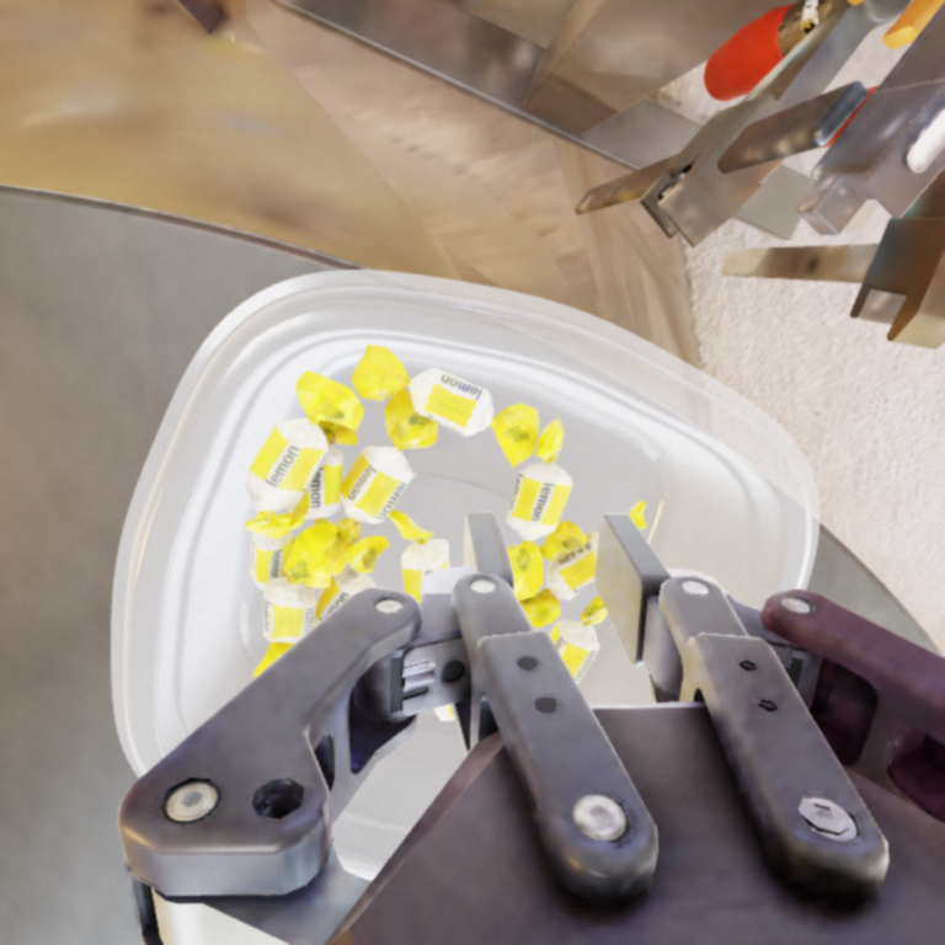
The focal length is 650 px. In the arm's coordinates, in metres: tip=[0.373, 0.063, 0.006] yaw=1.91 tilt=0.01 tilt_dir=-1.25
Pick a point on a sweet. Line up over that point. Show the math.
Sweet: at (529, 511)
Spot straight below the gripper: (529, 503)
Error right in the image ≈ 0.000 m
Error up in the image ≈ -0.002 m
Image right, in the arm's axes = (cos(yaw), sin(yaw)) = (cos(1.91), sin(1.91)) = (-0.333, 0.943)
Image up, in the arm's axes = (-sin(yaw), cos(yaw)) = (-0.943, -0.333)
Move = error right × image right + error up × image up = 0.000 × (-0.333, 0.943) + (-0.002) × (-0.943, -0.333) = (0.002, 0.001) m
Target = tip + move = (0.373, 0.063) + (0.002, 0.001) = (0.375, 0.064) m
Length of the move = √(0.002² + 0.001²) = 0.002 m
Lined up before the move (within 0.02 m)? 0.002 < 0.02, so yes
